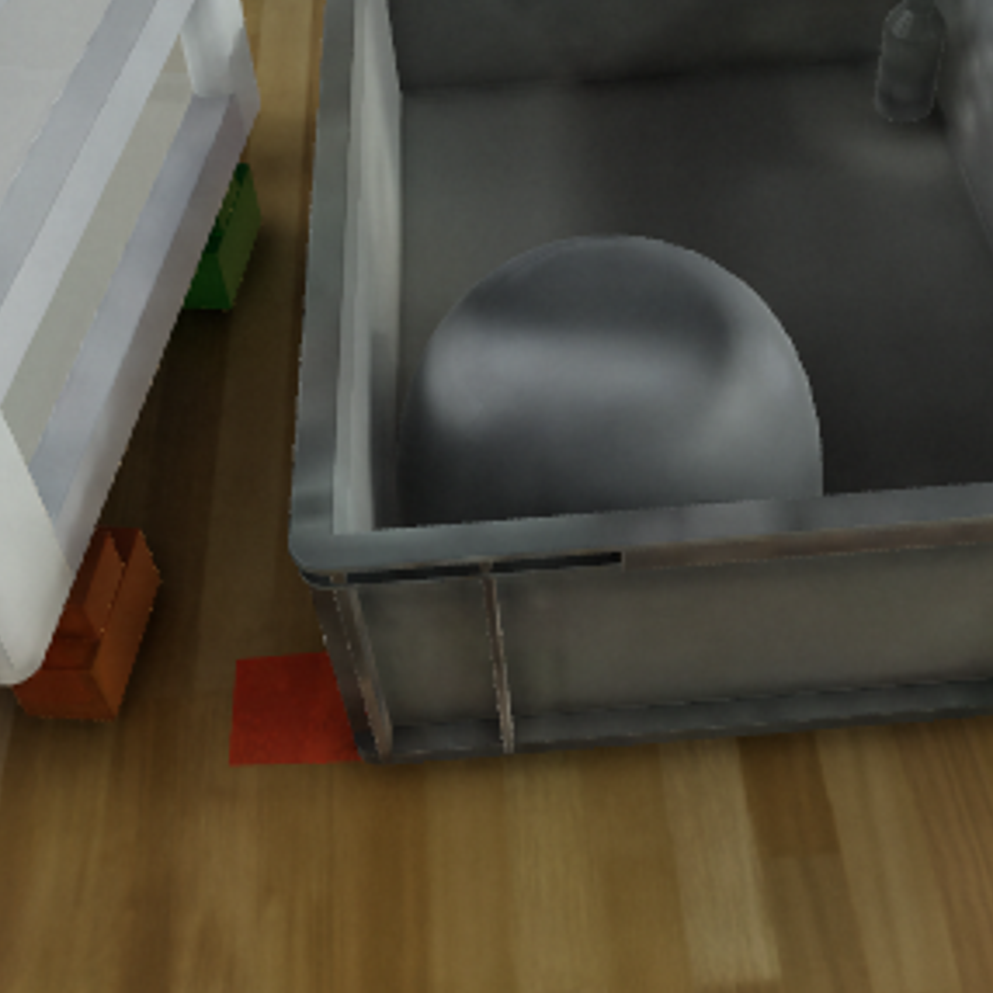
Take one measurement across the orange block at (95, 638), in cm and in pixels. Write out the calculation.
True span ≈ 6.9 cm
Opposite edges: (54, 718), (145, 543)
Apparent span = √((145 − 54)² + (718 − 543)²) = 197 px
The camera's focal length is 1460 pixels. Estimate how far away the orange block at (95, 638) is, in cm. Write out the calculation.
Depth = focal length × true span / apparent span = 1460 × 6.9 / 197 = 51.1 cm
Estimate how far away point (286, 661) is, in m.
0.52
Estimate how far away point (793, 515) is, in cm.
40.3
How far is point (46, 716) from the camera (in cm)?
51.2
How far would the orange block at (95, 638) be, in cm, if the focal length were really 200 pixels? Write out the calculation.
Depth = focal length × true span / apparent span = 200 × 6.9 / 197 = 7.0 cm
